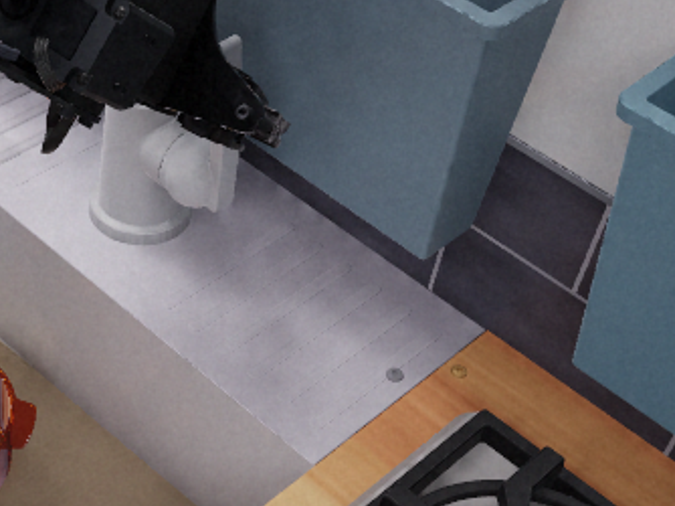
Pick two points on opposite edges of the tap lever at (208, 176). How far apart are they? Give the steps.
True size ≈ 3.3 cm
Edges: (164, 159), (234, 187)
Apparent size = √((234 - 164)² + (187 - 159)²) = 75 px
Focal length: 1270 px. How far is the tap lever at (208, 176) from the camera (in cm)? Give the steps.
Depth = focal length × true size / apparent size = 1270 × 3.3 / 75 = 55.9 cm
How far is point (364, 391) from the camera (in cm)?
54.4
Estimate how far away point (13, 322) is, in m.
0.66
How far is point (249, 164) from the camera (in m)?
0.64
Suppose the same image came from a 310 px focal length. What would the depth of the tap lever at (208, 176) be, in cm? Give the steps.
Depth = focal length × true size / apparent size = 310 × 3.3 / 75 = 13.6 cm
